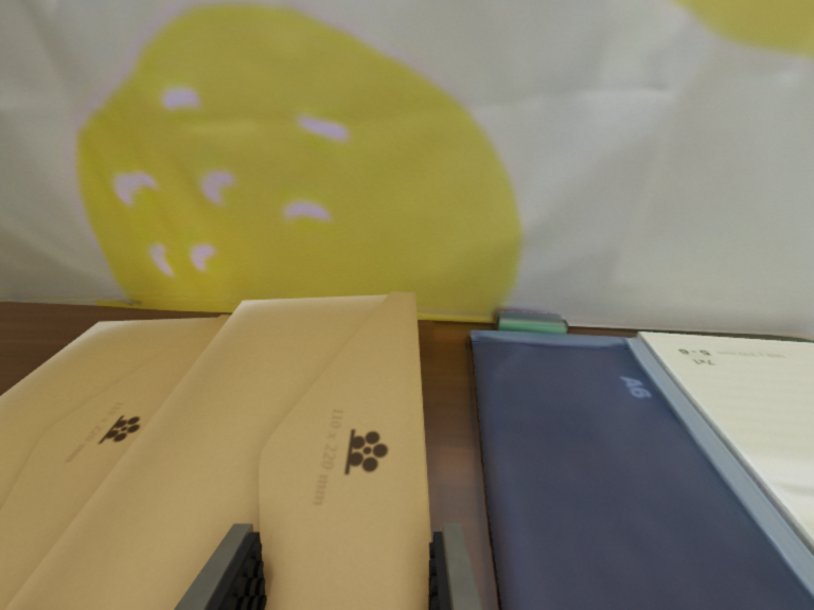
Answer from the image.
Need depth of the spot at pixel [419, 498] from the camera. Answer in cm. approximately 9.9 centimetres
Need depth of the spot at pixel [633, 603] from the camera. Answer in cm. approximately 10.3 centimetres
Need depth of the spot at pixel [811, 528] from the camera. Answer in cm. approximately 12.2 centimetres
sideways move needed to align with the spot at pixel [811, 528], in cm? 16.4 centimetres right
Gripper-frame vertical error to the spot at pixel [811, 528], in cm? 2.8 centimetres down
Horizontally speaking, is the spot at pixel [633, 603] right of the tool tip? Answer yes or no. yes
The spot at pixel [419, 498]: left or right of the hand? right
